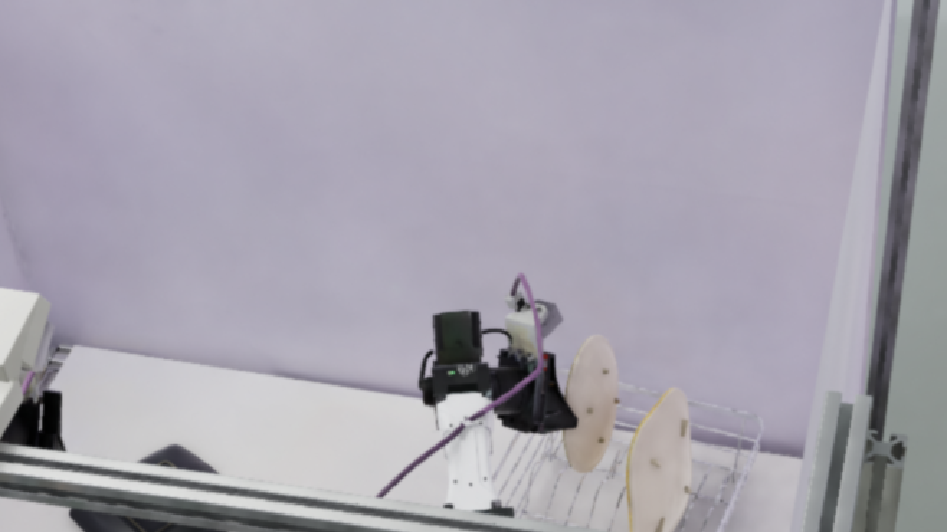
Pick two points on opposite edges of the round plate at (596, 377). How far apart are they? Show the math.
Actual size ≈ 17.8 cm
Edge pixels: (589, 471), (594, 335)
Size in the image = sqrt((594 - 589)^2 + (471 - 335)^2) = 136 px
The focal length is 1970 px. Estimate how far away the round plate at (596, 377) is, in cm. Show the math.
Depth = focal length * actual size / size in the image = 1970 * 17.8 / 136 = 257.8 cm
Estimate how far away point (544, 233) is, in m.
2.599
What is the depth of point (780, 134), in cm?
239.5
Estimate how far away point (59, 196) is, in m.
2.769
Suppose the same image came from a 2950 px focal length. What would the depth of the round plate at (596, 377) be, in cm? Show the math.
Depth = focal length * actual size / size in the image = 2950 * 17.8 / 136 = 386.1 cm
